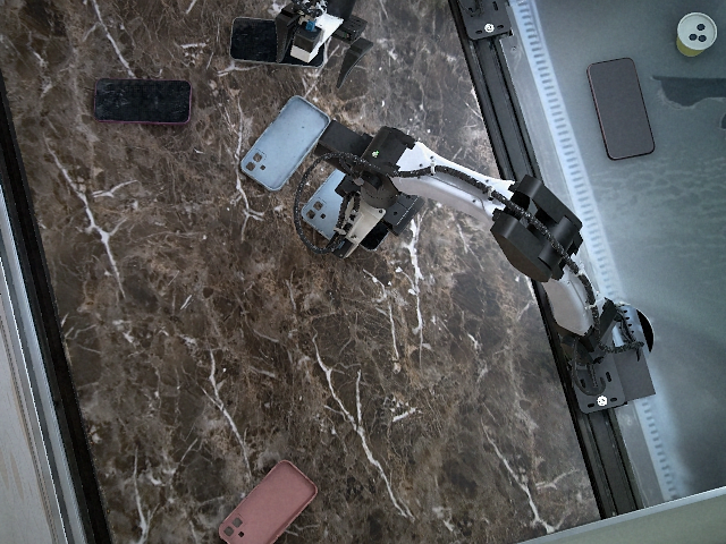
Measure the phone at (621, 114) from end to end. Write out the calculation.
Physical size ≈ 16.1 cm
Edge pixels: (608, 60), (632, 157)
Size in the image = √((632 − 608)² + (157 − 60)²) = 100 px
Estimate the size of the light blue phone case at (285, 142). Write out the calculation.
Physical size ≈ 15.1 cm
Edge pixels: (256, 181), (314, 105)
Size in the image = √((314 − 256)² + (181 − 105)²) = 96 px
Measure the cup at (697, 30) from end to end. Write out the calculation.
Physical size ≈ 6.6 cm
Edge pixels: (697, 12), (697, 55)
Size in the image = 55 − 12 = 43 px
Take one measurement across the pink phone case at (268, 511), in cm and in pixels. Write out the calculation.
Physical size ≈ 7.4 cm
Edge pixels: (249, 494), (286, 527)
Size in the image = √((286 − 249)² + (527 − 494)²) = 50 px
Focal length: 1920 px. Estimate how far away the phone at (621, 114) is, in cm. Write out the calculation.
Distance = focal length × physical size / size in the image = 1920 × 16.1 / 100 = 309.1 cm
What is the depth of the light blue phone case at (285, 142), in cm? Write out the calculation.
Distance = focal length × physical size / size in the image = 1920 × 15.1 / 96 = 302.0 cm
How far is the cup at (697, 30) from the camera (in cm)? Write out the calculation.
Distance = focal length × physical size / size in the image = 1920 × 6.6 / 43 = 294.7 cm
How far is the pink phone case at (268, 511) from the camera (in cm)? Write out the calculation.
Distance = focal length × physical size / size in the image = 1920 × 7.4 / 50 = 284.2 cm
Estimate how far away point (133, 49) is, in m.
2.984
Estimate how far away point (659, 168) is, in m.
2.961
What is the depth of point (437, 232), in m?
2.930
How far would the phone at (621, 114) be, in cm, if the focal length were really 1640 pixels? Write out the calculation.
Distance = focal length × physical size / size in the image = 1640 × 16.1 / 100 = 264.0 cm
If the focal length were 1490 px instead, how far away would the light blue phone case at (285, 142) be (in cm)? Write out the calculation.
Distance = focal length × physical size / size in the image = 1490 × 15.1 / 96 = 234.4 cm
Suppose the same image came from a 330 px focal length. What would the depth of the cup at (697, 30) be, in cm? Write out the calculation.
Distance = focal length × physical size / size in the image = 330 × 6.6 / 43 = 50.7 cm
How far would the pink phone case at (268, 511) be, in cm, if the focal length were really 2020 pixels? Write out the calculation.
Distance = focal length × physical size / size in the image = 2020 × 7.4 / 50 = 299.0 cm
